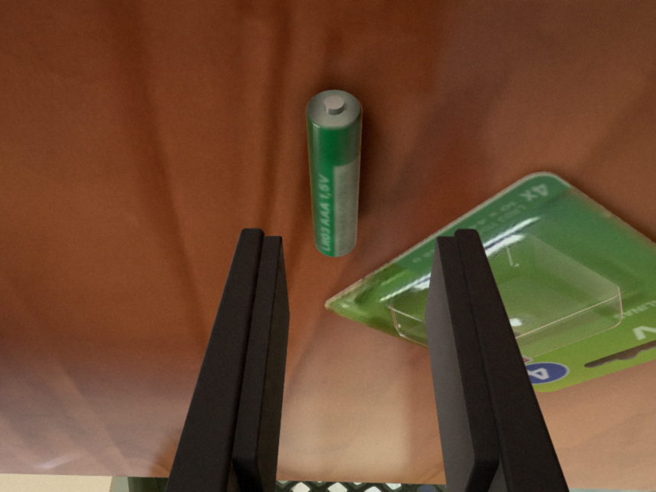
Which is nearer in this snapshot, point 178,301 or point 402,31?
point 402,31

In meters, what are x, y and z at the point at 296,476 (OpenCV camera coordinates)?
(-0.021, 0.157, 0.393)

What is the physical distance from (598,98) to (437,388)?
0.063 metres

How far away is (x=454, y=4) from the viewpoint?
0.092 meters

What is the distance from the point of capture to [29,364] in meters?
0.222

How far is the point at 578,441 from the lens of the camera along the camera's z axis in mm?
316

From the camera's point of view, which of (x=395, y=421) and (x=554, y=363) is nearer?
(x=554, y=363)

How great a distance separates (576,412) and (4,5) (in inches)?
10.78

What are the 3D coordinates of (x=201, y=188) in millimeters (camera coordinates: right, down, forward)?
(-29, -13, 132)

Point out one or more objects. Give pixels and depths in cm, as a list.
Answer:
- green loose battery (337, 133): 10.2 cm

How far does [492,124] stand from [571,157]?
0.070 ft

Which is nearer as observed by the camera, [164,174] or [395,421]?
[164,174]

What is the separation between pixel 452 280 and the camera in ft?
0.298

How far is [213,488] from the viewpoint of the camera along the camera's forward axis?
6.7 cm

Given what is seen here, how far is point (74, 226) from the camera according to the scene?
145 millimetres

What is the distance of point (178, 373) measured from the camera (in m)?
0.231

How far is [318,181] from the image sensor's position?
4.52 inches

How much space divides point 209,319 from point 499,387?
129 mm
